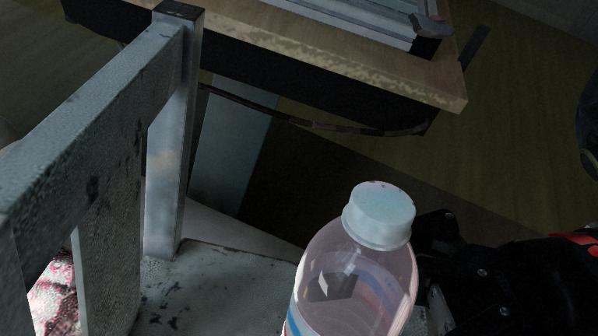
What is the distance between the camera and pixel (457, 262)? About 27cm
For this image, determine the depth of pixel (334, 30). About 68cm
Roughly how far is pixel (445, 250) from pixel (127, 121) in the actual scene? About 21cm
Camera-to-pixel (342, 41) range? About 66cm
Estimate, in the real 3D scene, the distance from pixel (457, 262) to pixel (459, 78). About 48cm
